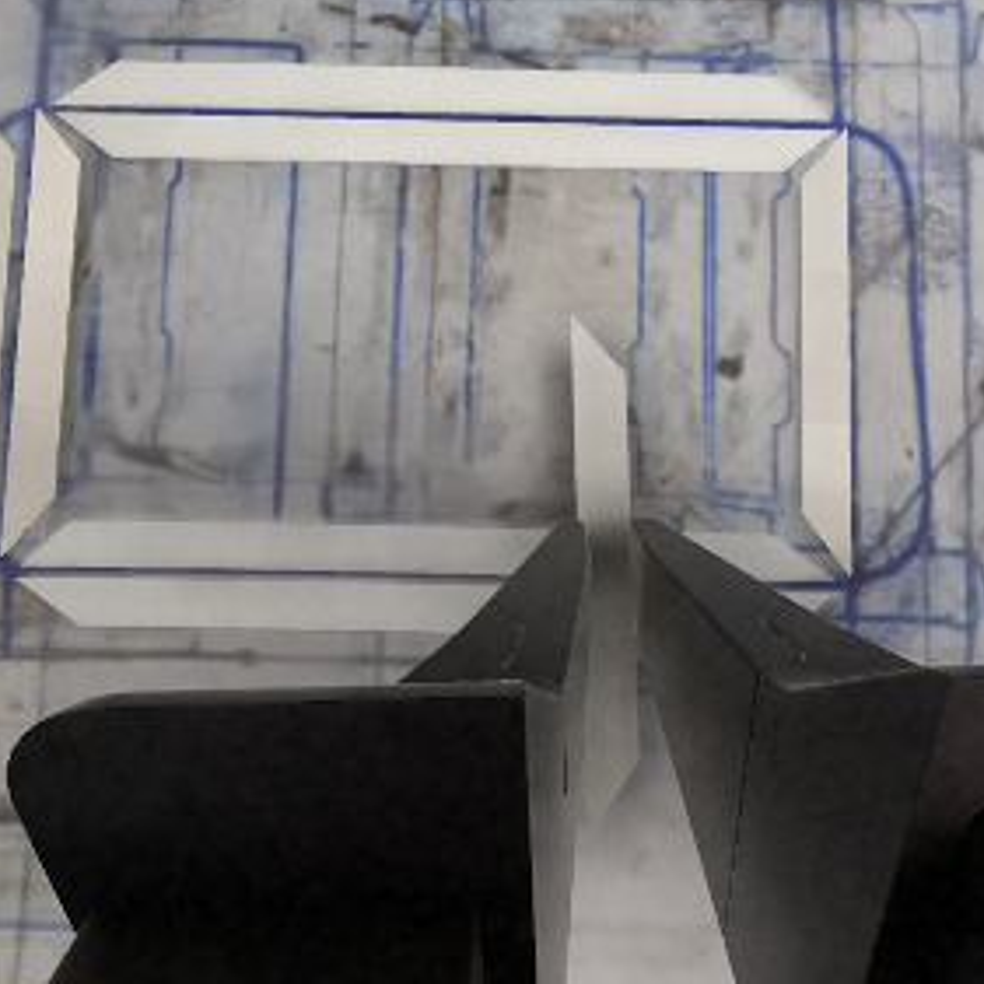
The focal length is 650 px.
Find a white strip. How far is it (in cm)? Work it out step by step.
Location: (43, 229)
Opposite edges: (27, 528), (59, 134)
Apparent size = √((59 − 27)² + (528 − 134)²) = 395 px
True size ≈ 7.8 cm
Depth = focal length × true size ÷ apparent size = 650 × 7.8 ÷ 395 = 12.8 cm
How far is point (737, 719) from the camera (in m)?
0.064
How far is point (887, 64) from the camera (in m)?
0.133
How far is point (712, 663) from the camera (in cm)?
7.0
